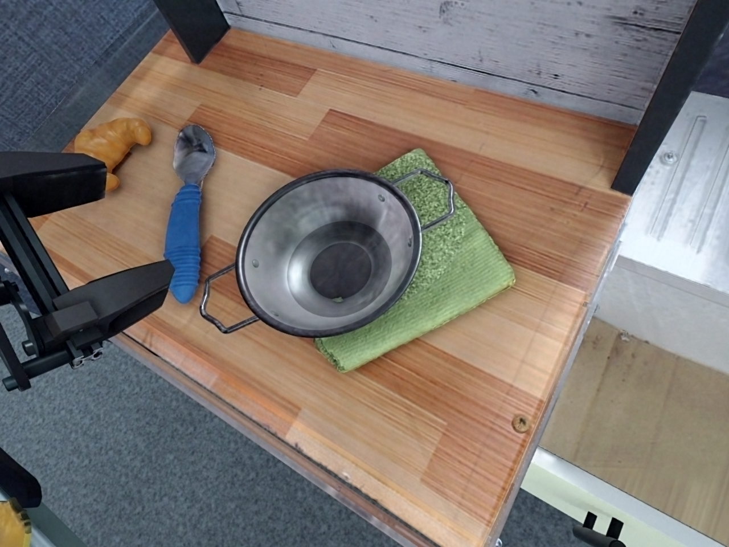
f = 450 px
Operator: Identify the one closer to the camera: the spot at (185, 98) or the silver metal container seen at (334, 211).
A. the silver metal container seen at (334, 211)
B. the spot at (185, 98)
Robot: A.
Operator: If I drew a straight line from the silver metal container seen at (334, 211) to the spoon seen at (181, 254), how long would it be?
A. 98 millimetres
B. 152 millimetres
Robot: A.
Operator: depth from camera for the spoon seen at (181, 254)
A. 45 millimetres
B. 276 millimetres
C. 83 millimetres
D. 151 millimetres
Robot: B.
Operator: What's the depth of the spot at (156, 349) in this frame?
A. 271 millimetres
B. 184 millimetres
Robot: A.
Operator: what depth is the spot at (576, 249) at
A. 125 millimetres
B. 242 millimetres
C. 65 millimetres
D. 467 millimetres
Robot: B.
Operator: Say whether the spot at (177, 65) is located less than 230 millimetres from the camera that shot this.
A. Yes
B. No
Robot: B.
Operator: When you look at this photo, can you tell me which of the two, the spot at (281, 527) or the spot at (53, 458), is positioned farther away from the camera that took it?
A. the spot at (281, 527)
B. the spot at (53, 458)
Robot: B.
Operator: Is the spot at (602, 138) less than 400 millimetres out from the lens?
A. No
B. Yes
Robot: B.
